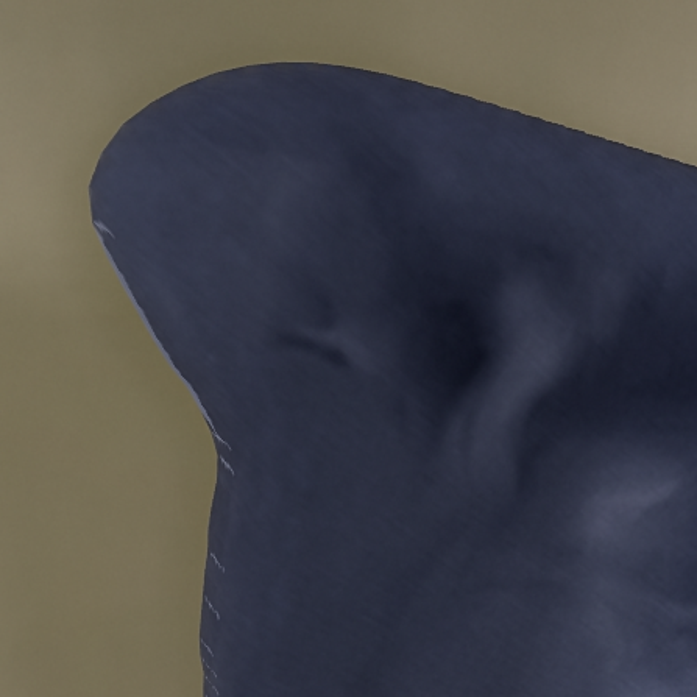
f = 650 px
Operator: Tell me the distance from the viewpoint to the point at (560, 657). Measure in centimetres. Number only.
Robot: 9.9
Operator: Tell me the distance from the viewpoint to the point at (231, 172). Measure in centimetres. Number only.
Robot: 6.8
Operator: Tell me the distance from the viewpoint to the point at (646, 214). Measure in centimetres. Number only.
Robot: 8.6
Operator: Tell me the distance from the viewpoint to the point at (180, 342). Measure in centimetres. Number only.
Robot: 7.2
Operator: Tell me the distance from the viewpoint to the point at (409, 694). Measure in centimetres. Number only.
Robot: 9.0
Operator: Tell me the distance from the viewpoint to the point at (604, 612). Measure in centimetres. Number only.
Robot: 10.0
